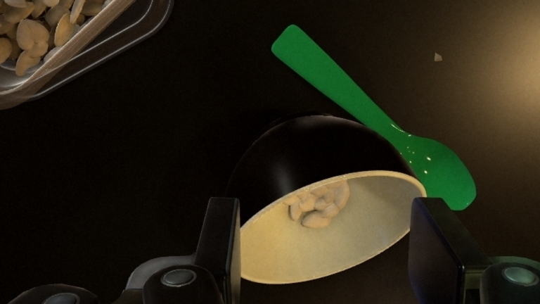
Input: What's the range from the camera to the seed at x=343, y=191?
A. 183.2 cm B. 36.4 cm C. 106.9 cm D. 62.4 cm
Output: B. 36.4 cm
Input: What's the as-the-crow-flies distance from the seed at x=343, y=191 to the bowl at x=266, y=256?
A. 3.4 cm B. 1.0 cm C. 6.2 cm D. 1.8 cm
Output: C. 6.2 cm
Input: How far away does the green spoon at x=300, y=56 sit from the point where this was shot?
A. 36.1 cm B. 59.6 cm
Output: A. 36.1 cm
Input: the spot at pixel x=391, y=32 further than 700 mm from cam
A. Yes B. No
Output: B. No
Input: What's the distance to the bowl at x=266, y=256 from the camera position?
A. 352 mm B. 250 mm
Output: A. 352 mm
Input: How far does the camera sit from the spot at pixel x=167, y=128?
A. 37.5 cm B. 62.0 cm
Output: A. 37.5 cm
